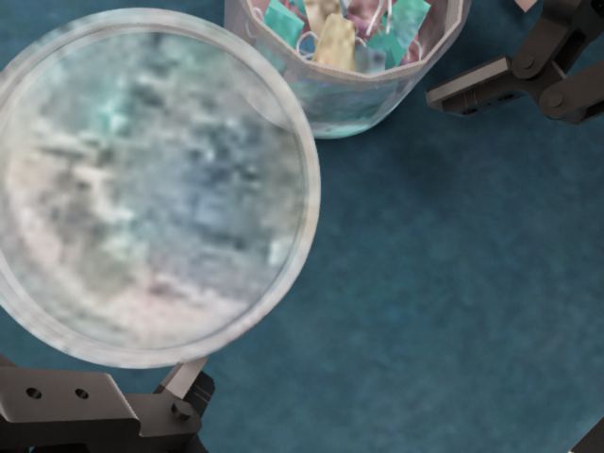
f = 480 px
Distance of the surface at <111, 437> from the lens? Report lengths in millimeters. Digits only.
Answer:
85
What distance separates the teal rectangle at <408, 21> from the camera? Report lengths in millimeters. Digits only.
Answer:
202
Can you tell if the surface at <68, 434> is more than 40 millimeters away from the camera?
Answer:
Yes
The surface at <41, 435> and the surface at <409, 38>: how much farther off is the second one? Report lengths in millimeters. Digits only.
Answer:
126
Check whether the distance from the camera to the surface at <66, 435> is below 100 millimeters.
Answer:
Yes
